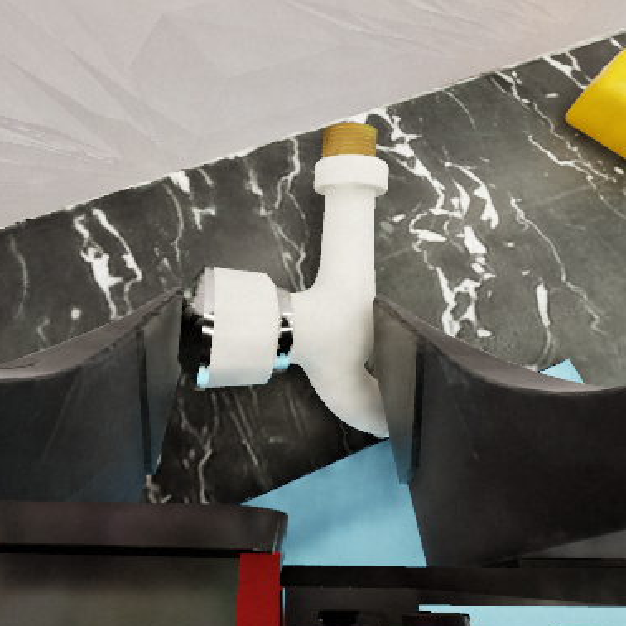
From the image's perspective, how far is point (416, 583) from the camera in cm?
7.6

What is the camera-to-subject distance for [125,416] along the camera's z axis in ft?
0.335

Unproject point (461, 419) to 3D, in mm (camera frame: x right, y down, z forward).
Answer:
(30, 19, 91)

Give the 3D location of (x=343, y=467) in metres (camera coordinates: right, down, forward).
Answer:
(0.010, 0.050, 0.160)

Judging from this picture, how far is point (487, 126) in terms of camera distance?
0.678 feet

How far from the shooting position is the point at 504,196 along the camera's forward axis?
198 millimetres

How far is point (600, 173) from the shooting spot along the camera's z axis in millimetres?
206

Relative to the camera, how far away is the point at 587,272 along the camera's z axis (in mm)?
193

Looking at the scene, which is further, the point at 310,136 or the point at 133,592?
the point at 310,136

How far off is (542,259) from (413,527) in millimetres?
127

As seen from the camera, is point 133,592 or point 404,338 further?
point 404,338

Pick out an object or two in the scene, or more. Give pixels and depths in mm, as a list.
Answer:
- white tap (280, 327): 128 mm

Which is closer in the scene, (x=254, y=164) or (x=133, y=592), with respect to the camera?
(x=133, y=592)

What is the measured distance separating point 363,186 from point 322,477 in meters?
0.105

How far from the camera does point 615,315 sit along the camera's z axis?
7.48 inches

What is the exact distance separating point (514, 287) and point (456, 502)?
121 mm

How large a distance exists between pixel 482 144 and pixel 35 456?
0.224m

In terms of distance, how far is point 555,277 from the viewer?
19.1cm
